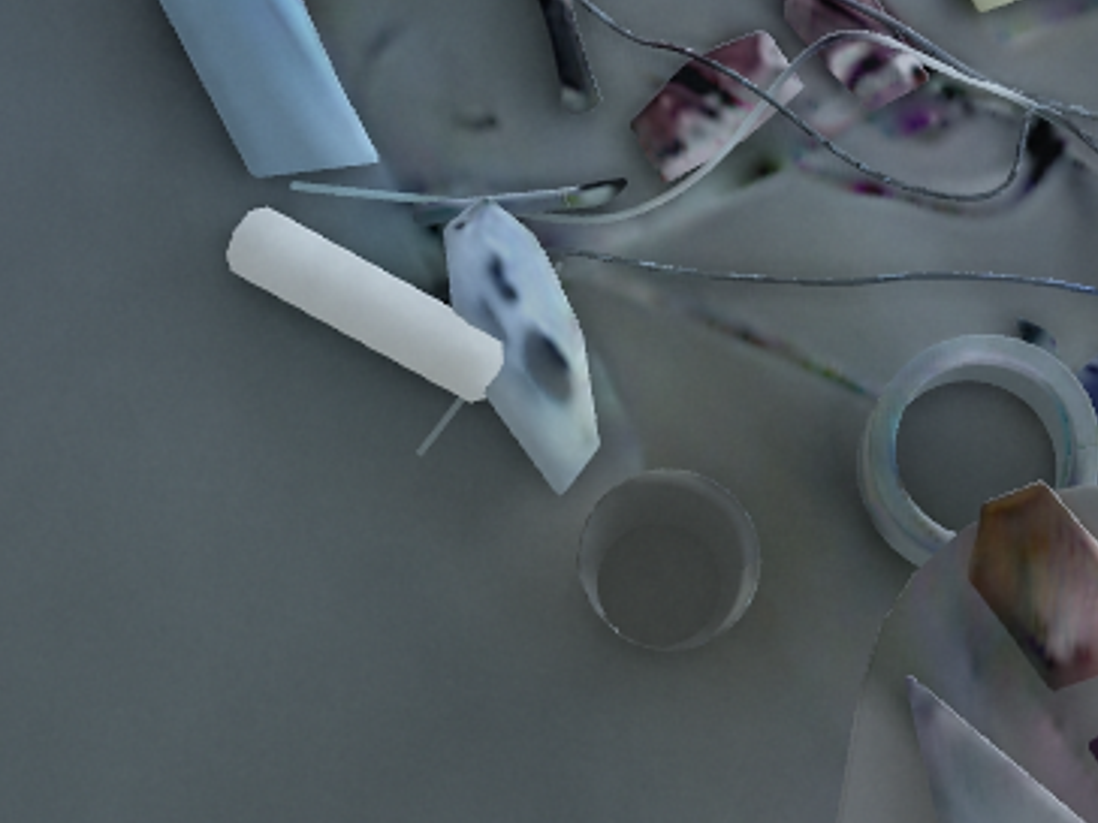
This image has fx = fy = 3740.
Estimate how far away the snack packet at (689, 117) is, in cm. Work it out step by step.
True span ~ 3.7 cm
Opposite edges: (660, 90), (721, 147)
Span in the image = sqrt((721 - 660)**2 + (147 - 90)**2) = 83 px
Depth = focal length * true span / span in the image = 3740 * 3.7 / 83 = 166.7 cm
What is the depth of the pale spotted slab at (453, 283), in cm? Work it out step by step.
True span ~ 8.1 cm
Opposite edges: (399, 364), (503, 211)
Span in the image = sqrt((503 - 399)**2 + (364 - 211)**2) = 185 px
Depth = focal length * true span / span in the image = 3740 * 8.1 / 185 = 163.8 cm
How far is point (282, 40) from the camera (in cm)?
163.0
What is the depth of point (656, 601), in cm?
163.2
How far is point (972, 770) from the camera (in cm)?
147.3
